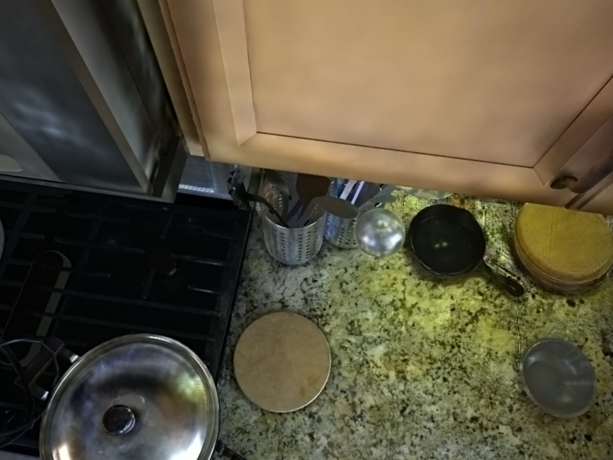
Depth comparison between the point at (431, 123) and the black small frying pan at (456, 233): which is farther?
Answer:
The black small frying pan at (456, 233)
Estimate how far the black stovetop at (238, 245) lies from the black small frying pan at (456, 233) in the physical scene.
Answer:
Roughly 17.9 in
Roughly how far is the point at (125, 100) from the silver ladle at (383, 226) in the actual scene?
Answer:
Roughly 18.3 in
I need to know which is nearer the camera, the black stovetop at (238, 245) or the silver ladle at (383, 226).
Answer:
The silver ladle
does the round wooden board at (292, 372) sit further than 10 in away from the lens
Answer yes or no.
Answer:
Yes
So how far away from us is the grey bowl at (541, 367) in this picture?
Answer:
Roughly 34.5 in
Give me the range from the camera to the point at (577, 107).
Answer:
Roughly 13.0 in
